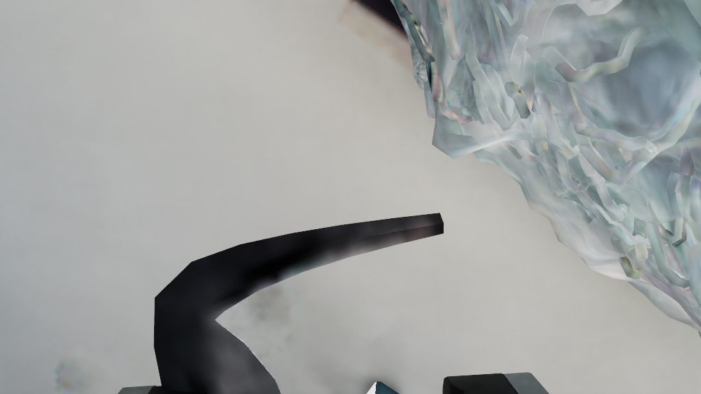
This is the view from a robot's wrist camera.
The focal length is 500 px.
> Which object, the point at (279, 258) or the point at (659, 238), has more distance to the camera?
The point at (659, 238)
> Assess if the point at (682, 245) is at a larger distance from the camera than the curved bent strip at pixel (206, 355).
Yes
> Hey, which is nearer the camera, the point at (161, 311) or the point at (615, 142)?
The point at (161, 311)
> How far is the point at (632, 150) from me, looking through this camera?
Approx. 0.122 m
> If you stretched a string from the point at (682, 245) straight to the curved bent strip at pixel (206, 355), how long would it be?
Approx. 0.126 m
